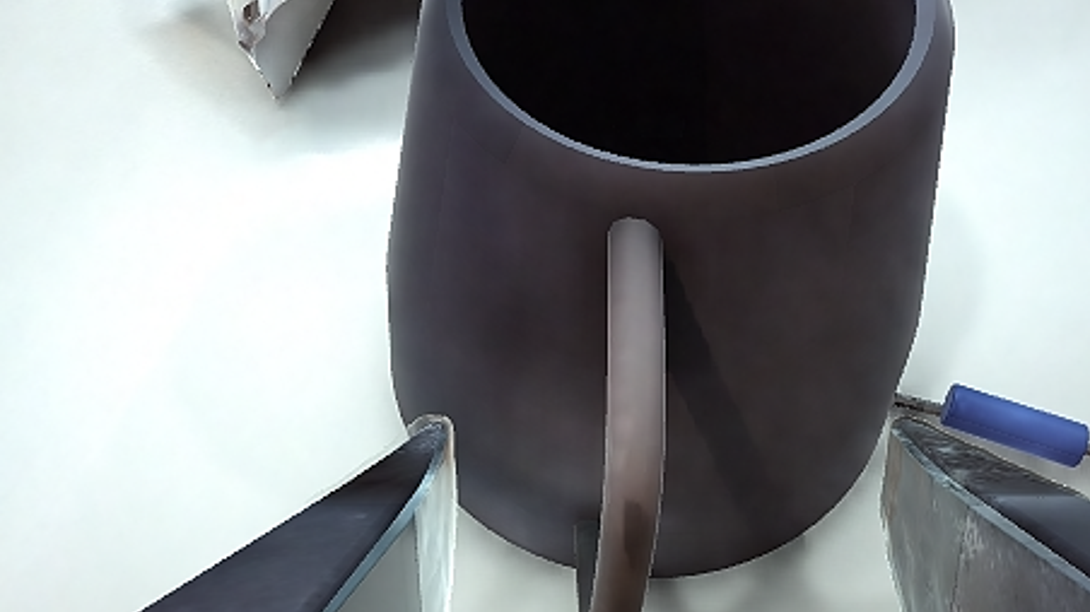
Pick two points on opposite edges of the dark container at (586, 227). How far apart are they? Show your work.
True size: about 12.6 cm
Endpoints: (393, 201), (925, 274)
Apparent size = sqrt((925 - 393)^2 + (274 - 201)^2) = 537 px
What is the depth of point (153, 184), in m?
0.372
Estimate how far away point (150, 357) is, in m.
0.334
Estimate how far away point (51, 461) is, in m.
0.315
